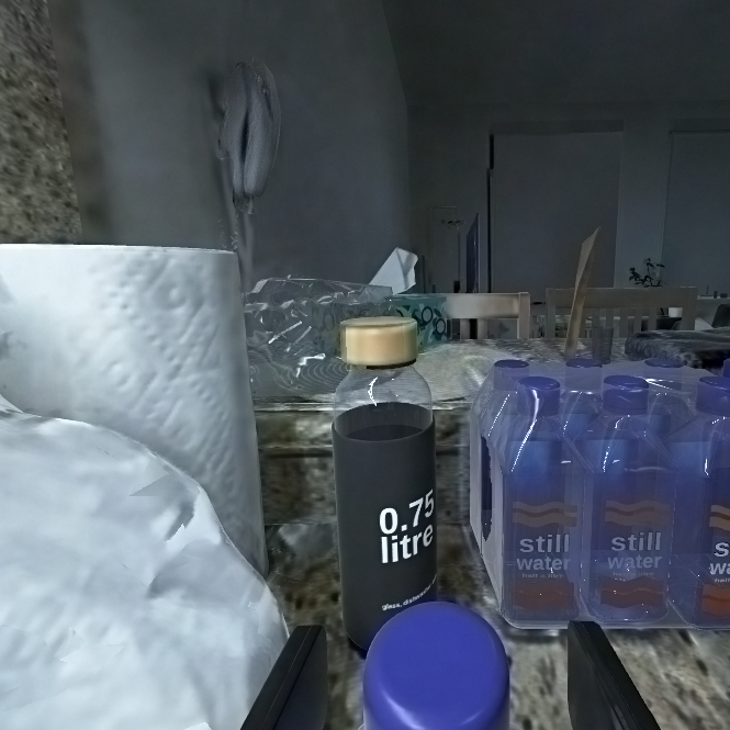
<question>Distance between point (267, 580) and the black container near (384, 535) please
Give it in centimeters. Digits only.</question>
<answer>16.5</answer>
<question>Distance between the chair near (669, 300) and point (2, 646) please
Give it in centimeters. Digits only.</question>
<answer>133.9</answer>
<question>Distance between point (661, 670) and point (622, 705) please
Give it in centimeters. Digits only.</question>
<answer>27.4</answer>
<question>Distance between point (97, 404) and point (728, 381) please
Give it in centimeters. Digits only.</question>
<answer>40.8</answer>
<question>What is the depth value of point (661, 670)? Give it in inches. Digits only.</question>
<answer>9.6</answer>
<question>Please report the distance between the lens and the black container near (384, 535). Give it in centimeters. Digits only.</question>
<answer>27.3</answer>
